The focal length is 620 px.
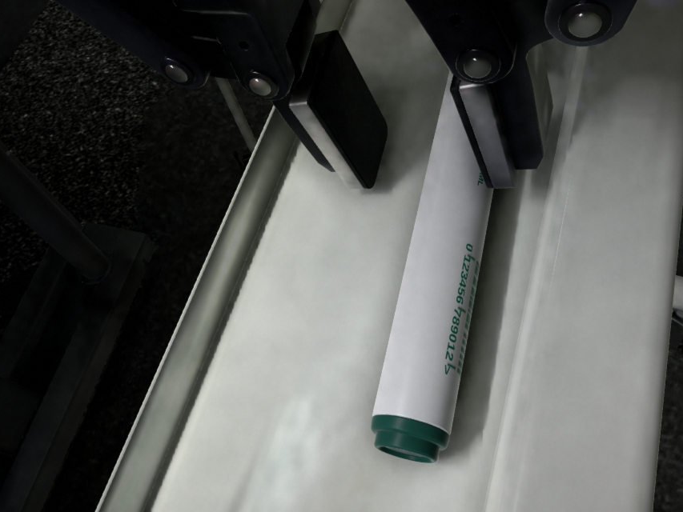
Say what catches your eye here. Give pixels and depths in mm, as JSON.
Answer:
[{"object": "marker", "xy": [451, 234], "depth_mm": 142}]

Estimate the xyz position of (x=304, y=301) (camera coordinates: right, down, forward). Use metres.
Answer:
(-0.009, 0.011, 0.156)

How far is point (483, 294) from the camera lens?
0.15 m

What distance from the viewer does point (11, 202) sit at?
638 mm

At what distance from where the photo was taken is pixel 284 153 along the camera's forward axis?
17.5 cm

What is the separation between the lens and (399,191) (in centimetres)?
16.8

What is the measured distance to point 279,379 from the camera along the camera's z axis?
14.8cm

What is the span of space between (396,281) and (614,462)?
6.6 cm

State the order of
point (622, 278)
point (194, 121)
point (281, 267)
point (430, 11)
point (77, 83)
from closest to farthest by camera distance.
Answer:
point (430, 11) < point (622, 278) < point (281, 267) < point (194, 121) < point (77, 83)

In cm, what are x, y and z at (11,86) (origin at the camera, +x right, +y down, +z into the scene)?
(-61.1, -31.5, 112.8)

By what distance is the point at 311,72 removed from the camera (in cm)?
14.0

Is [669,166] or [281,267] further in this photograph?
[281,267]

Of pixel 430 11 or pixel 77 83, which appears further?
pixel 77 83

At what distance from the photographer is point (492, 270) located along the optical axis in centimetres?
15.6

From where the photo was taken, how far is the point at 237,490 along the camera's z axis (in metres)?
0.14

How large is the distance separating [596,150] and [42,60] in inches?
48.68

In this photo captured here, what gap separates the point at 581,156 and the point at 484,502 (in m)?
0.08

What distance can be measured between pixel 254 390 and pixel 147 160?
94.0 cm
